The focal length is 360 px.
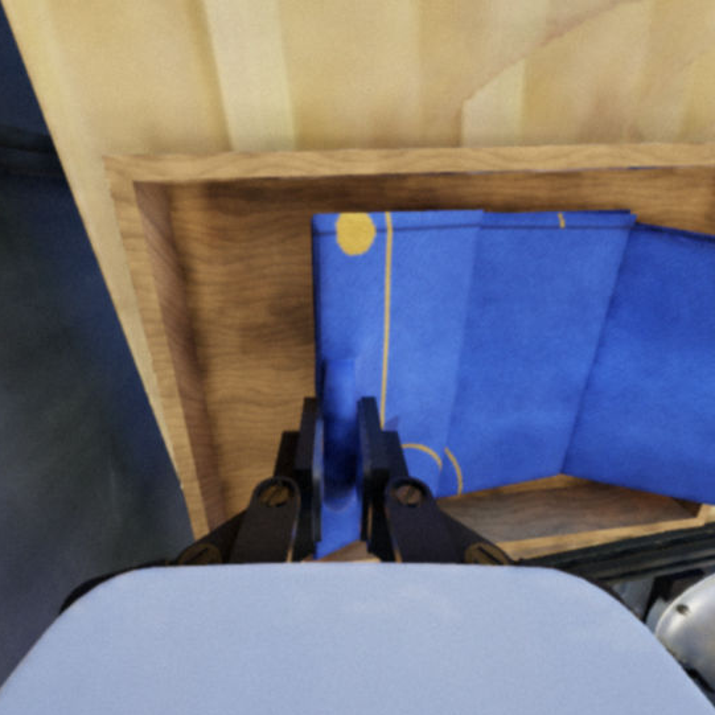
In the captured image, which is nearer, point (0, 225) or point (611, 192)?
point (611, 192)

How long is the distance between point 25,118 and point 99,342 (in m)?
0.285

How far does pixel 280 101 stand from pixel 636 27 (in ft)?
0.520

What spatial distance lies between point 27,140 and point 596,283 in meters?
0.524

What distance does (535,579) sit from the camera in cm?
6.5

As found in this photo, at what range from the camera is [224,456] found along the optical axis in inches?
8.29

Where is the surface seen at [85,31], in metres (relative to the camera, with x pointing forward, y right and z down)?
(0.124, -0.104, -0.125)

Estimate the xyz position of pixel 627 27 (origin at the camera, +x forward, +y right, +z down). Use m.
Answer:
(0.158, 0.116, -0.145)

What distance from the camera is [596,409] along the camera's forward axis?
0.719ft

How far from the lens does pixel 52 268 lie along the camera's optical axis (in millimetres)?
401

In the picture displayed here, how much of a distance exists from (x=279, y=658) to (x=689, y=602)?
1.333 feet

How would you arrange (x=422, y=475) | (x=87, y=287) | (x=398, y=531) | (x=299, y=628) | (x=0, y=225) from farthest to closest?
(x=87, y=287)
(x=0, y=225)
(x=422, y=475)
(x=398, y=531)
(x=299, y=628)

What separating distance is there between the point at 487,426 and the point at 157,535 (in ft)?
1.741

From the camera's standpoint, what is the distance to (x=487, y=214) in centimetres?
15.7

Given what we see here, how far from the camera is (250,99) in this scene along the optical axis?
14.3 cm

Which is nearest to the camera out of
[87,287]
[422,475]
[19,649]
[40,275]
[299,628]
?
[299,628]

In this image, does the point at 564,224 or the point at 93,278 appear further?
the point at 93,278

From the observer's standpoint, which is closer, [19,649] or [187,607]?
[187,607]

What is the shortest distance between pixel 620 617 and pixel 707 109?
0.775ft

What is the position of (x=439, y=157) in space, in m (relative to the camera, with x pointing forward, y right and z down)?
(0.130, 0.029, -0.073)

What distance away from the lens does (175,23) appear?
0.421 feet

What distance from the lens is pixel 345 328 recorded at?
12.8 cm

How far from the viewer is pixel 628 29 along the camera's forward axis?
0.520ft
